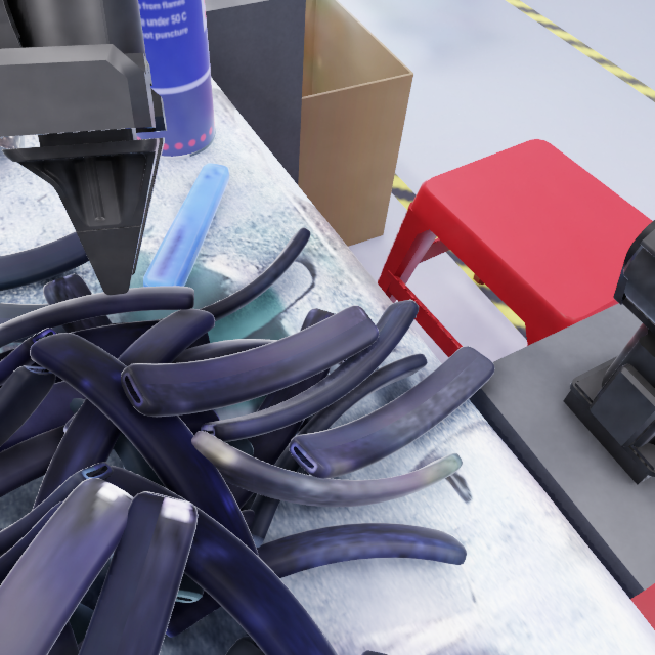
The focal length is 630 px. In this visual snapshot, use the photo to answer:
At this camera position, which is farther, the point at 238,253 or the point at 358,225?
the point at 358,225

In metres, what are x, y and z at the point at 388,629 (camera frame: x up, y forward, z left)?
(-0.135, 0.280, -0.027)

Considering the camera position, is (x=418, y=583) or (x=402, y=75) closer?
(x=418, y=583)

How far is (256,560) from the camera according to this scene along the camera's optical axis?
23.7 cm

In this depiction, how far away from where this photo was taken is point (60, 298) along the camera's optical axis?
33.2cm

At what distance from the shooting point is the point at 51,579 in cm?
20.5

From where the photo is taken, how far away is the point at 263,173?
0.476 meters

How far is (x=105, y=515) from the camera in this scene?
0.718 ft

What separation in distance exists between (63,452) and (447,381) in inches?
7.91

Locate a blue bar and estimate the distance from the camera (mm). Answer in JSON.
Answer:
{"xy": [205, 202], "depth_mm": 430}

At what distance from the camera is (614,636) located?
288 millimetres

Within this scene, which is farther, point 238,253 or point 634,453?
point 238,253

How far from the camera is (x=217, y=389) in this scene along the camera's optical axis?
11.32 inches

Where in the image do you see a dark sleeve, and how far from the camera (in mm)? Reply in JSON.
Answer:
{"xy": [178, 295], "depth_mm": 319}

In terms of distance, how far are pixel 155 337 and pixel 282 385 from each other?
6.6 centimetres

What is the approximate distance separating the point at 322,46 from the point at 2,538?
1441 millimetres

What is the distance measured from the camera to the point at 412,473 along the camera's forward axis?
29.7 cm

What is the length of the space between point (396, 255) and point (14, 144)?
0.750 metres

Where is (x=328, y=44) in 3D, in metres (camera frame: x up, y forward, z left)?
(0.651, 1.444, -0.001)
